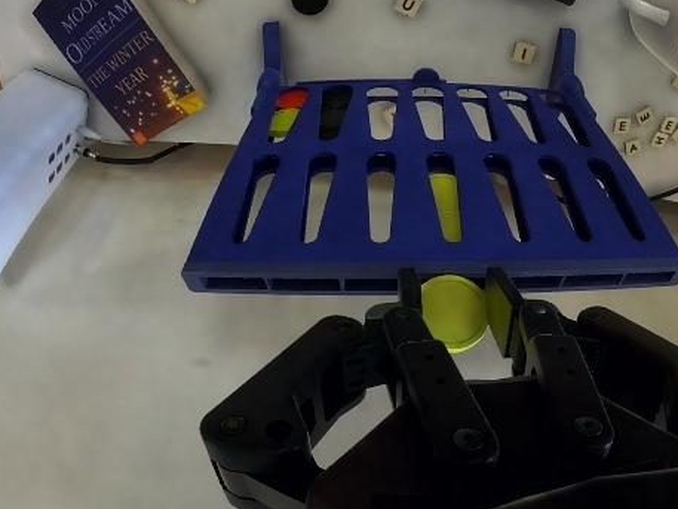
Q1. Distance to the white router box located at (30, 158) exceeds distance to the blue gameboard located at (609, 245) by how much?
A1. 12.9 centimetres.

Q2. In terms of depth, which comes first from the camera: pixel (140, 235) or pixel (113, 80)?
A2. Pixel (113, 80).

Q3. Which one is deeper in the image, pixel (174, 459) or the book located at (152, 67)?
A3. The book located at (152, 67).

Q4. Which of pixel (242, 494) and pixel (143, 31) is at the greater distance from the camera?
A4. Pixel (143, 31).

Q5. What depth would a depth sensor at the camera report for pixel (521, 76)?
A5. 33.8 centimetres.

